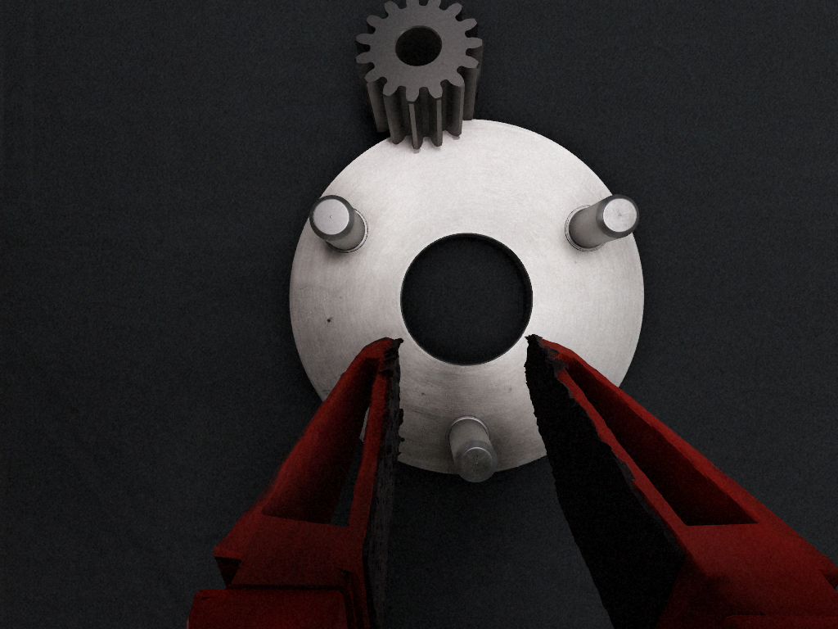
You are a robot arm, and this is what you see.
Q1. In the image from the wrist camera, what shift lines the gripper up on the gear? Say it as you would aloud.
A1. one centimetre to the left and six centimetres up

Q2. By how much, and which way, is the surface at (788, 98) off to the side of the gripper? Say it as you would aloud.
A2. fourteen centimetres to the right

Q3. What would it take, sideways and vertically, for the arm to point at the surface at (232, 476)? Say it as you would aloud.
A3. nine centimetres to the left and eight centimetres down

Q4. Depth of the gear from the viewer? Say it as you would aloud.
A4. thirteen centimetres

Q5. With respect to the gripper, is the surface at (10, 386) located on the left or on the right?
A5. left

Q6. How far is the surface at (232, 476) in front of your fingers, counting only the direction they point? Say it as you would aloud.
A6. four centimetres

